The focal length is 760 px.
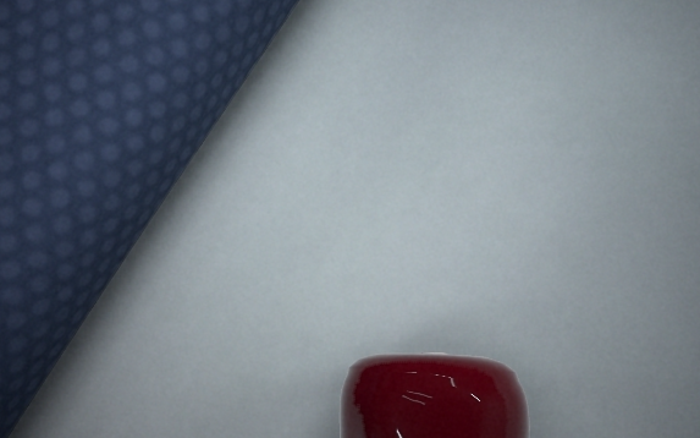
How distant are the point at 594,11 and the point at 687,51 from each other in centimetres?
2.4

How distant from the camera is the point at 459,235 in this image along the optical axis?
0.593 feet

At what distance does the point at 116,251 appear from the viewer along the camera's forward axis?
17.5 centimetres

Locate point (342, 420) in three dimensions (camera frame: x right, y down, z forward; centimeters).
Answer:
(-0.1, 3.9, 14.9)

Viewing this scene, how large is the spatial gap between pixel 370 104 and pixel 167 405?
0.088m

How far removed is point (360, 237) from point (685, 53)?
0.299ft

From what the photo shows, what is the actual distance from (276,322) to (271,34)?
0.229 ft

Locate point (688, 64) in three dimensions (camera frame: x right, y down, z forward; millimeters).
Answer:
(82, -38, 183)

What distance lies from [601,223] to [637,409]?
0.043 m

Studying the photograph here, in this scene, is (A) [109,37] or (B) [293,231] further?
(B) [293,231]

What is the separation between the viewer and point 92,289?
17.5 centimetres

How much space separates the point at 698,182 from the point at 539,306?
4.8 cm

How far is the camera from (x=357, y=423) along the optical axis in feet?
0.469

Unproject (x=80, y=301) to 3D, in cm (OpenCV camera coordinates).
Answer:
(-6.1, 1.9, 17.3)

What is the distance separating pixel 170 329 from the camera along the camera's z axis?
0.603ft

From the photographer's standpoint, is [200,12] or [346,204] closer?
[200,12]

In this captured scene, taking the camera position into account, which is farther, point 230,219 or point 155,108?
point 230,219

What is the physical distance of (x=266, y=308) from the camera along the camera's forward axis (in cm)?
18.2

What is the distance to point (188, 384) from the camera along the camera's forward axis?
181 mm

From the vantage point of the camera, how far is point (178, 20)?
16.3 centimetres

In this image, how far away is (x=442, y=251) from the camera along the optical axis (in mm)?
180
